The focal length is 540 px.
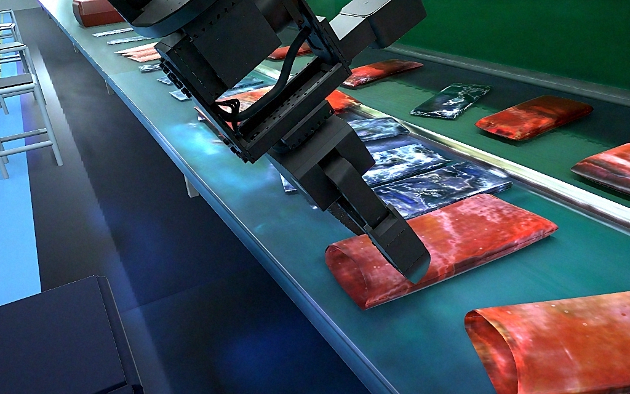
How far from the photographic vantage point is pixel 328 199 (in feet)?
1.277

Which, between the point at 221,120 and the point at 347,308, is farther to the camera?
the point at 347,308

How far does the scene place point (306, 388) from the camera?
1329 millimetres

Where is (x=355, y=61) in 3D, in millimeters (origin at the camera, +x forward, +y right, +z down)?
(1301, 99, -328)

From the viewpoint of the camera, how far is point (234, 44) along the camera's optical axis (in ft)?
1.088

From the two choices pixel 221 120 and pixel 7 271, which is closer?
pixel 221 120

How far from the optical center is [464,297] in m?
0.455

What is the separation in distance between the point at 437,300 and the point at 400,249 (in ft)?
0.274

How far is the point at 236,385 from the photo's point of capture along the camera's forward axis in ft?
4.459

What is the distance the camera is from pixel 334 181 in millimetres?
375

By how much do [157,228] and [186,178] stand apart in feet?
0.976

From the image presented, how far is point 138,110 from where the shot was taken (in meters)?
1.086

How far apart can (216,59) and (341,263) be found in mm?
250

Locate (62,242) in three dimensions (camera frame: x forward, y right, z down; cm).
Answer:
(212.5, -100.1, 18.2)

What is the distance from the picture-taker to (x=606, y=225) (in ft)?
1.761

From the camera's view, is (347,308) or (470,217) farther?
(470,217)

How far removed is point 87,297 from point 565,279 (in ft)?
2.633
